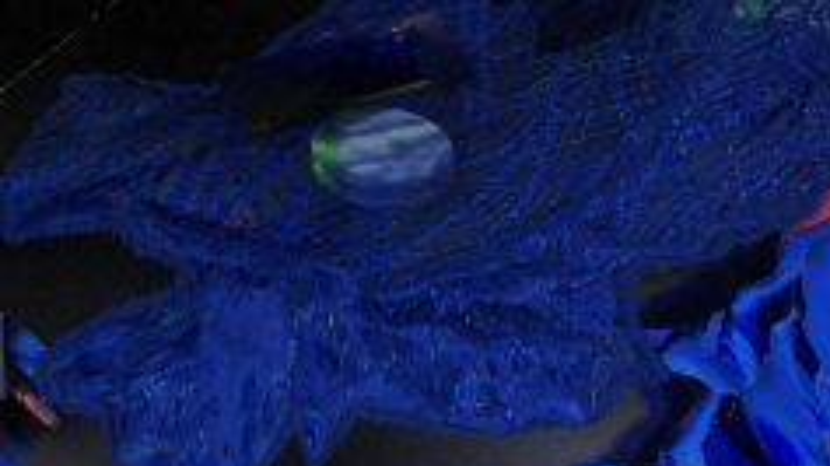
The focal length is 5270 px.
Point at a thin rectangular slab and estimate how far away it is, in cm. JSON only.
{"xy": [400, 54], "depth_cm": 379.3}
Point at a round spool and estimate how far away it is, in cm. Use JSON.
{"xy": [404, 148], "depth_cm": 368.1}
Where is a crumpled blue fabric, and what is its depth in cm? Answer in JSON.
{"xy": [628, 183], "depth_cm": 366.5}
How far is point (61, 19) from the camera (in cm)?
403.6
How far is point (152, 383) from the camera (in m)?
3.432
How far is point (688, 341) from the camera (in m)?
3.536
